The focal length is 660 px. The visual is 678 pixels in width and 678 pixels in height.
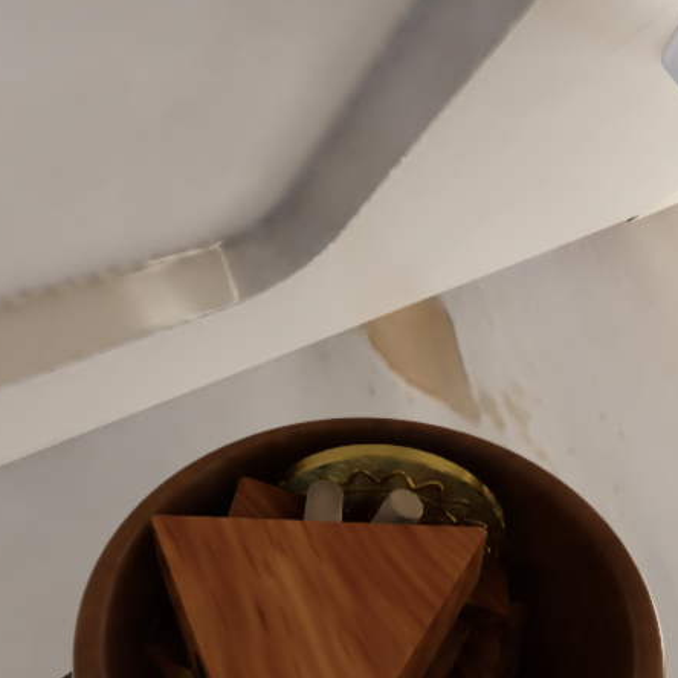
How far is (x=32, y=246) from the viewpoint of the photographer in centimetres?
13.5

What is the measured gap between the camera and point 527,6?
0.13 metres

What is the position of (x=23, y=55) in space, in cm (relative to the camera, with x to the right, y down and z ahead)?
(-4.3, -3.9, 9.3)

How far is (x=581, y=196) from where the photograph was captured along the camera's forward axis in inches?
19.48

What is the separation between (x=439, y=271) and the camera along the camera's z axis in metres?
0.43

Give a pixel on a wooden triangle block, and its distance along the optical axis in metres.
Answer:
[290, 669], 0.066 metres

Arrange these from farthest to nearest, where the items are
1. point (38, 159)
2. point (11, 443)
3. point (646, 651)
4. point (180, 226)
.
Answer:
point (11, 443) > point (180, 226) > point (38, 159) > point (646, 651)

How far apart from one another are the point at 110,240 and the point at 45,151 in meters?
0.04

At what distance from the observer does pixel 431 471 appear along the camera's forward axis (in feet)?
0.30

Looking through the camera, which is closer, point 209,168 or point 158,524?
point 158,524

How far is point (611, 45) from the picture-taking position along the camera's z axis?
0.23 metres

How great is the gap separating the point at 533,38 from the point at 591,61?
5.9cm

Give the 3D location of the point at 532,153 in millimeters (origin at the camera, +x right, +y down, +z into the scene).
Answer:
(90, -86, 303)

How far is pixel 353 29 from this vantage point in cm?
13.1

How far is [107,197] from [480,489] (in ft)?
0.30

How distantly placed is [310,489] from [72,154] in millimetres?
72

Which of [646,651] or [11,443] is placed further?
[11,443]

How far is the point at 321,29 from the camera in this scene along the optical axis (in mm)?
125
